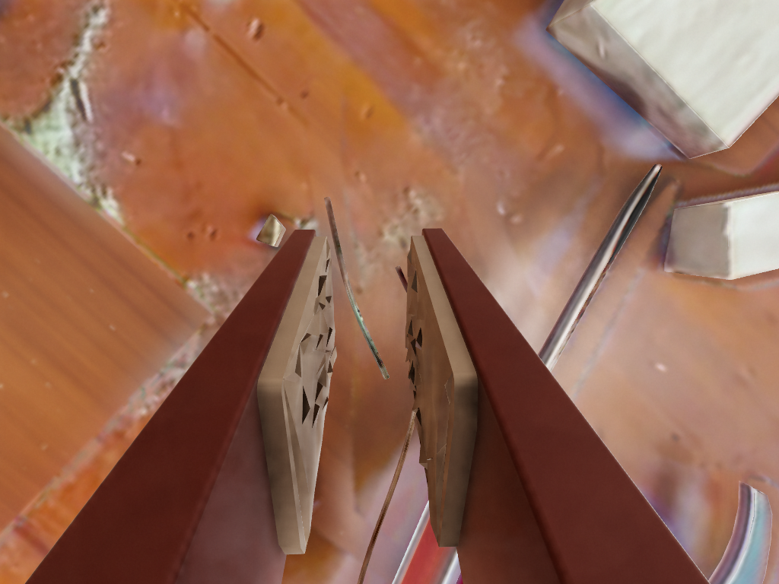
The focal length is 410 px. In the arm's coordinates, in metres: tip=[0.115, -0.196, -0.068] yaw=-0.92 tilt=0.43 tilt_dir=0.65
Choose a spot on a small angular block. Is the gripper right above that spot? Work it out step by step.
Small angular block: at (272, 224)
Where the gripper would land: (370, 290)
Gap right in the picture ≈ -0.023 m
Gap up in the picture ≈ 0.015 m
Picture right, in the arm's axes = (cos(yaw), sin(yaw)) = (cos(-0.92), sin(-0.92)) = (0.606, -0.796)
Picture up, in the arm's axes = (-sin(yaw), cos(yaw)) = (0.796, 0.606)
Move = gap right * picture right + gap up * picture up = -0.023 * (0.606, -0.796) + 0.015 * (0.796, 0.606) = (-0.002, 0.027) m
New position = tip + move = (0.115, -0.196) + (-0.002, 0.027) = (0.113, -0.169) m
Length of the move = sqrt((-0.002)^2 + 0.027^2) = 0.027 m
Lined up (within 0.02 m)? 0.027 >= 0.02, so no
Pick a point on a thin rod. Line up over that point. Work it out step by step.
Thin rod: at (330, 219)
Where the gripper would land: (370, 290)
Gap right in the picture ≈ -0.009 m
Gap up in the picture ≈ 0.017 m
Picture right, in the arm's axes = (cos(yaw), sin(yaw)) = (cos(-0.92), sin(-0.92)) = (0.606, -0.796)
Picture up, in the arm's axes = (-sin(yaw), cos(yaw)) = (0.796, 0.606)
Move = gap right * picture right + gap up * picture up = -0.009 * (0.606, -0.796) + 0.017 * (0.796, 0.606) = (0.008, 0.017) m
New position = tip + move = (0.115, -0.196) + (0.008, 0.017) = (0.123, -0.179) m
Length of the move = sqrt(0.008^2 + 0.017^2) = 0.019 m
Lined up already (within 0.02 m)? 0.019 < 0.02, so yes
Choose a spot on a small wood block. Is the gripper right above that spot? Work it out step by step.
Small wood block: at (726, 225)
Where the gripper would land: (370, 290)
Gap right in the picture ≈ 0.085 m
Gap up in the picture ≈ 0.014 m
Picture right, in the arm's axes = (cos(yaw), sin(yaw)) = (cos(-0.92), sin(-0.92)) = (0.606, -0.796)
Picture up, in the arm's axes = (-sin(yaw), cos(yaw)) = (0.796, 0.606)
Move = gap right * picture right + gap up * picture up = 0.085 * (0.606, -0.796) + 0.014 * (0.796, 0.606) = (0.063, -0.059) m
New position = tip + move = (0.115, -0.196) + (0.063, -0.059) = (0.178, -0.255) m
Length of the move = sqrt(0.063^2 + (-0.059)^2) = 0.086 m
Lined up (within 0.02 m)? 0.086 >= 0.02, so no
